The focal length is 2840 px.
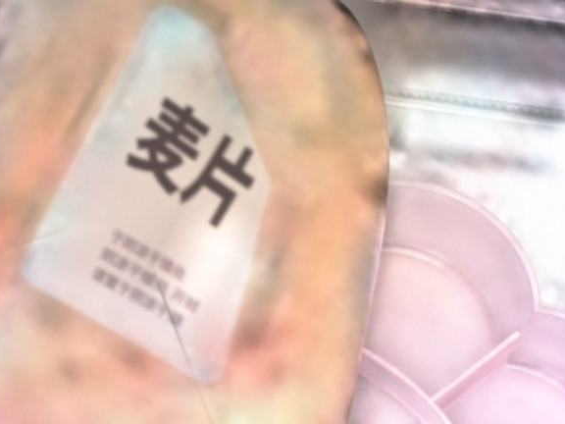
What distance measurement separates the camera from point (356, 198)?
574mm

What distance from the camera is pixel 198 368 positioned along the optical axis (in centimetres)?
55.2

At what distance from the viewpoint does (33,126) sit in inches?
22.34

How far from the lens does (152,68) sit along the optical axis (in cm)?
57.4

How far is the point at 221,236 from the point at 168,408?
0.038m

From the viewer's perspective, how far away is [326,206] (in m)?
0.570

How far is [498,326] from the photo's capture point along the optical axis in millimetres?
584

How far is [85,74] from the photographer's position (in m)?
0.573

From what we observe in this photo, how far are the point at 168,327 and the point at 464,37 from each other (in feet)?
0.321

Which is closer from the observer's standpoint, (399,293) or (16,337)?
(16,337)

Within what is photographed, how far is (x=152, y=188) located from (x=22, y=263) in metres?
0.031

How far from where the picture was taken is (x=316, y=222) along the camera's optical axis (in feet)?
1.866

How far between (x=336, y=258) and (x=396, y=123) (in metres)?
0.050

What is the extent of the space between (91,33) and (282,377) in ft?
0.267

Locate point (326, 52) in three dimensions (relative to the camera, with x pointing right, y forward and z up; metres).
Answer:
(0.009, 0.583, 0.033)

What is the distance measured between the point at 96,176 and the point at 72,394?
0.149 ft

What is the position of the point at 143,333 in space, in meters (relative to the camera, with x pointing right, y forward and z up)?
(-0.027, 0.554, -0.024)

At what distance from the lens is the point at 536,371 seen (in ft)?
1.904

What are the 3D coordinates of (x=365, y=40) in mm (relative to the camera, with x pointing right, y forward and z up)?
(17, 591, 36)
